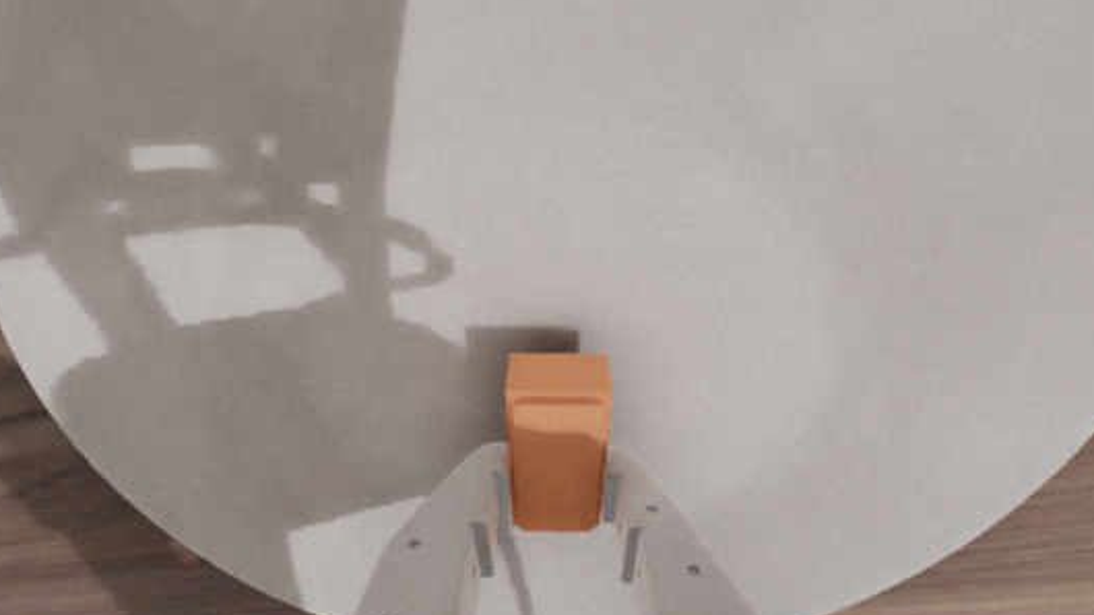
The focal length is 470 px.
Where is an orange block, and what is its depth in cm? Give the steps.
Pixel: (576, 395)
Edges: (508, 442), (608, 442)
Apparent span = 608 - 508 = 100 px
Actual span ~ 1.6 cm
Depth = focal length * actual span / apparent span = 470 * 1.6 / 100 = 7.5 cm
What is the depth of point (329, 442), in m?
0.10
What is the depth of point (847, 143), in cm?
6.3
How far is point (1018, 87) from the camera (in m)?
0.05
